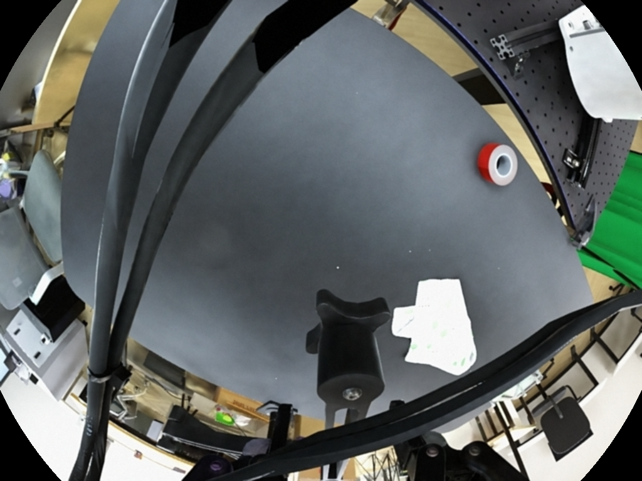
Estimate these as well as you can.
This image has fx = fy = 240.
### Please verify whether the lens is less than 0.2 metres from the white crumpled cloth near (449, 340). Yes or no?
No

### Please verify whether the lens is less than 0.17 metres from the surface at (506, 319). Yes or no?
No

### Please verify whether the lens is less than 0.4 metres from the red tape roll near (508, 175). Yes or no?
Yes

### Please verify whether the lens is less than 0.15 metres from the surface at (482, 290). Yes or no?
No

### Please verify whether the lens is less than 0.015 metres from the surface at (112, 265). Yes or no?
No

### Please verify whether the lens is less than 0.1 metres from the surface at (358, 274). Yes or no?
No

